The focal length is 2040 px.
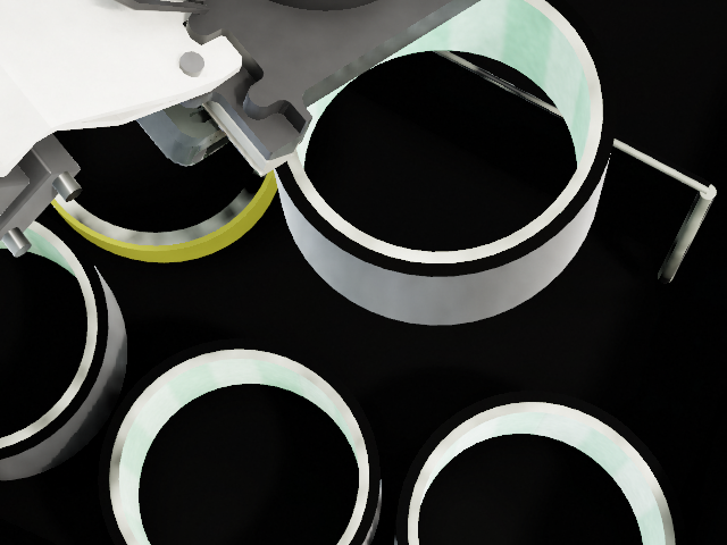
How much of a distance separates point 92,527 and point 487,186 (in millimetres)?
176

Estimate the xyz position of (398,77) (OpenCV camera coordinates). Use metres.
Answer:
(0.011, -0.064, 0.667)

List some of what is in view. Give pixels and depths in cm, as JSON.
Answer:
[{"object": "black tape roll", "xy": [539, 52], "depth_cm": 54.6}, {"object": "yellow tape roll", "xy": [233, 226], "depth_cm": 68.2}]

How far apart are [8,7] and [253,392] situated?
30.5 cm

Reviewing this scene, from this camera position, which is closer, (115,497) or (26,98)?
(26,98)

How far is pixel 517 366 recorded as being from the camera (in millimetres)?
687

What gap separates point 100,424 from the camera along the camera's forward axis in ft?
2.228

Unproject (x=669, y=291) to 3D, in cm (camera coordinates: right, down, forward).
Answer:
(10.4, 0.6, 69.3)

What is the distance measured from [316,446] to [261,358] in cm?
5.5

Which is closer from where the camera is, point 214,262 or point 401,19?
point 401,19

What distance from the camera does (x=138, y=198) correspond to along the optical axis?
702 mm

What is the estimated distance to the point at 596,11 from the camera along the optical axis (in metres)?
0.716

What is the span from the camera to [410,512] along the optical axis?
62.6 centimetres

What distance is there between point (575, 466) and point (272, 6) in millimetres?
295

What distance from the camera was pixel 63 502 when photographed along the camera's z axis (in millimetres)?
680

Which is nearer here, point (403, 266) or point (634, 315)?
point (403, 266)

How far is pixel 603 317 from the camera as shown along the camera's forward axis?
69.1 cm

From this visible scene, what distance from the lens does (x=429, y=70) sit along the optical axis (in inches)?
25.36
